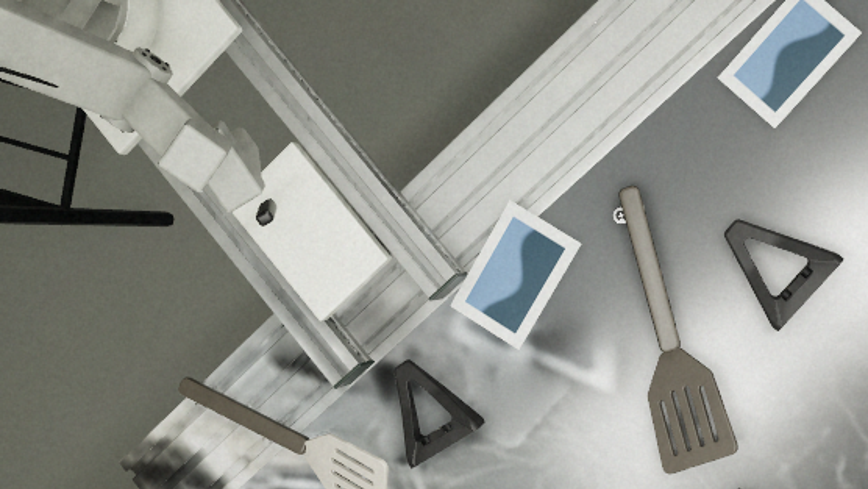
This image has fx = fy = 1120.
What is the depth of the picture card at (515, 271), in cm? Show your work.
Physical size ≈ 9.4 cm
Edges: (484, 327), (545, 221)
Size in pixels = sqrt((545 - 484)^2 + (327 - 221)^2) = 122 px
Depth = focal length * physical size / size in pixels = 1120 * 9.4 / 122 = 86.3 cm
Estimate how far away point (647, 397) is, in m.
0.847
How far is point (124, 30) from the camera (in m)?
0.817
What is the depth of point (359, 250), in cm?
86.1
